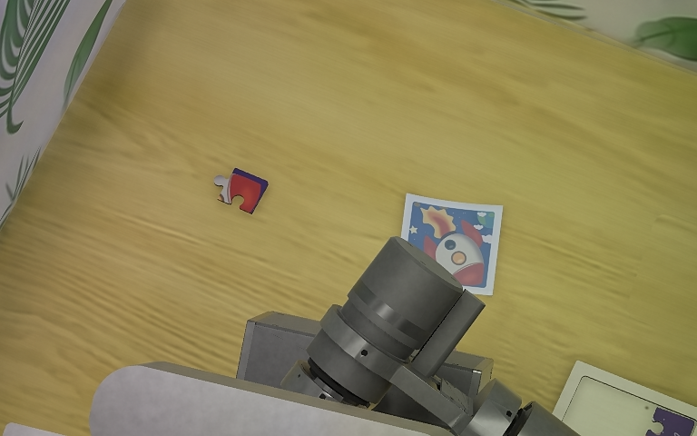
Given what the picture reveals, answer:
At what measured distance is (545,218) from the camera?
6.647ft

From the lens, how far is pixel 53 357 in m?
1.997

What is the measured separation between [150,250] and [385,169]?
7.61 inches

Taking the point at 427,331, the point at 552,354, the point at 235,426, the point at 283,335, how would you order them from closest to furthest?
1. the point at 235,426
2. the point at 427,331
3. the point at 283,335
4. the point at 552,354

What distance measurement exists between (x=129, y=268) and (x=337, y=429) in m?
0.948

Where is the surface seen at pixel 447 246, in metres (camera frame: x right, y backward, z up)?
(0.076, -2.019, -0.022)

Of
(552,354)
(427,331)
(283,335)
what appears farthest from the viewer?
(552,354)

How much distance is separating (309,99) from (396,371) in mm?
498

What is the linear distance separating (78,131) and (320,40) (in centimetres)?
20.7

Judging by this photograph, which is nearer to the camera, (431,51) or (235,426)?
(235,426)

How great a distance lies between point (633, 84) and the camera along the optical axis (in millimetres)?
2074

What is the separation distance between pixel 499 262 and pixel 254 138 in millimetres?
221

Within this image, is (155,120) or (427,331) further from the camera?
(155,120)

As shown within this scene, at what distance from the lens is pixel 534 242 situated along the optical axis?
201.7 centimetres

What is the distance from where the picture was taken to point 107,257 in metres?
2.032

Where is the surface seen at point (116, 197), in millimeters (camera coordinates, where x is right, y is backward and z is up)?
(-181, -2055, 16)

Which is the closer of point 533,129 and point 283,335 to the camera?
point 283,335

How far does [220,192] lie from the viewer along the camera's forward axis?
205.2 centimetres

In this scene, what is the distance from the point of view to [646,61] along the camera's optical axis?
2.083 metres

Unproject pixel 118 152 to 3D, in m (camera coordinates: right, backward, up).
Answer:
(-0.181, -2.073, 0.052)

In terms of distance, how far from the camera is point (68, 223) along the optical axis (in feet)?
6.716

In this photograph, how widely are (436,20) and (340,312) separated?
526 mm

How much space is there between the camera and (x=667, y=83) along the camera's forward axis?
2.073m
